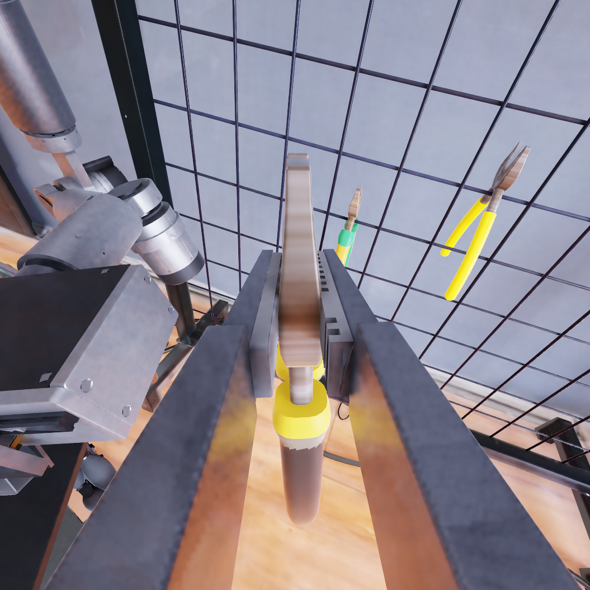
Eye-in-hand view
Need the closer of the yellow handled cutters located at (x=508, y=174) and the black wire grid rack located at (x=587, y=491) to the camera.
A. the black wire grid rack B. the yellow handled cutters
B. the yellow handled cutters
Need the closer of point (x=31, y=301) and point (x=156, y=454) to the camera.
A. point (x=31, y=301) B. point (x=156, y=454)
B. point (x=156, y=454)
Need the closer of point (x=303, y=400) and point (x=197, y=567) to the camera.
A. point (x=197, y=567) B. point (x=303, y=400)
A. point (x=197, y=567)
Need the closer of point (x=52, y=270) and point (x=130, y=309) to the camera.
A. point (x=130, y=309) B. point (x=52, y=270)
A. point (x=130, y=309)
